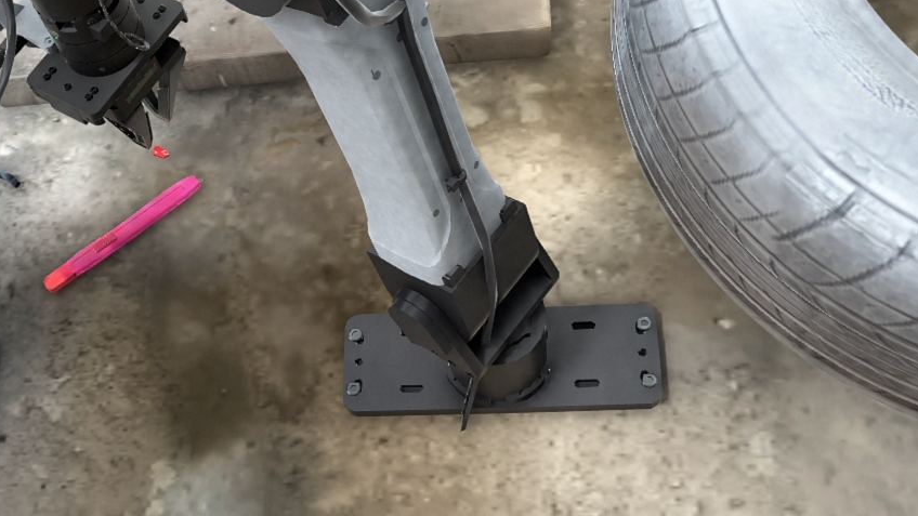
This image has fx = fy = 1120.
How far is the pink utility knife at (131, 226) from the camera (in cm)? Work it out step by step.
Actual size ≈ 13.9 cm
Edge pixels: (46, 287), (199, 178)
Apparent size = sqrt((199 - 46)^2 + (287 - 178)^2) = 188 px
Distance = focal length * actual size / apparent size = 1120 * 13.9 / 188 = 82.8 cm
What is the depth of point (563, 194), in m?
0.774
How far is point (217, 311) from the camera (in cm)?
79.0
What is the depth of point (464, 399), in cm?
71.0
